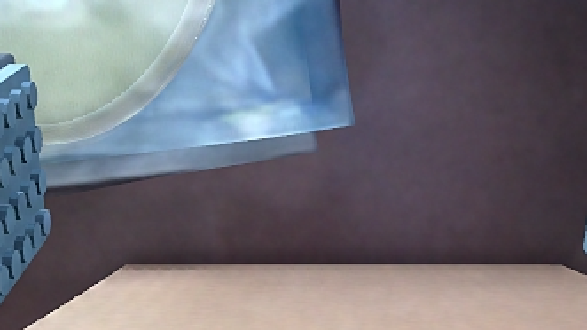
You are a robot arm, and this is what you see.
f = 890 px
Input: Kindly provide the distance between the surface at (586, 47) and the surface at (61, 236).
Output: 0.216 meters
Input: How far off is the surface at (499, 261) from the surface at (210, 178)?
Output: 0.118 meters
Input: Let me know the depth of the surface at (61, 236).
Output: 0.350 meters
Input: The surface at (499, 261) is how far from the camera?
Output: 0.348 meters
Input: Tell me how far into the scene the surface at (210, 178) sits, measured from the camera.
Output: 0.349 meters
Input: How long would a straight line from the surface at (534, 153) to the surface at (406, 25) be?
Output: 0.070 meters
